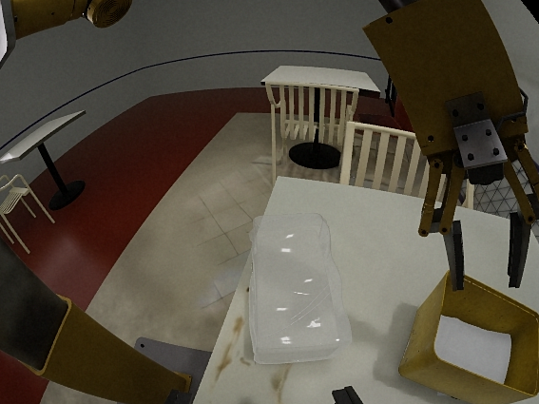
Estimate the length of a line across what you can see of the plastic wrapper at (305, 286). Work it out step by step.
Actual size ≈ 10.7 cm
Edges: (249, 291), (342, 283)
Apparent size = sqrt((342 - 249)^2 + (291 - 283)^2) = 93 px
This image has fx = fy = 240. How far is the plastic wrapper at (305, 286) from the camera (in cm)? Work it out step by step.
Distance = focal length * actual size / apparent size = 240 * 10.7 / 93 = 27.6 cm
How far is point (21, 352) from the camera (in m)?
0.211
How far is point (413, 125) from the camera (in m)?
0.122
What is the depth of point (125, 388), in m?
0.449
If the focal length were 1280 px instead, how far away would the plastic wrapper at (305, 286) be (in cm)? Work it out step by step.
Distance = focal length * actual size / apparent size = 1280 * 10.7 / 93 = 147.3 cm
